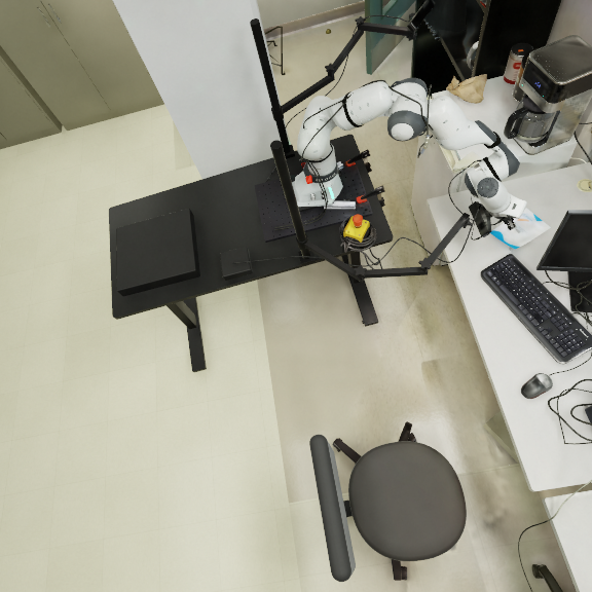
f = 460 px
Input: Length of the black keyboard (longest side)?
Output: 46 cm, roughly.
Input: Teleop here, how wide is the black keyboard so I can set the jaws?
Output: Maybe 17 cm.
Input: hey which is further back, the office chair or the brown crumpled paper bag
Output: That's the brown crumpled paper bag.
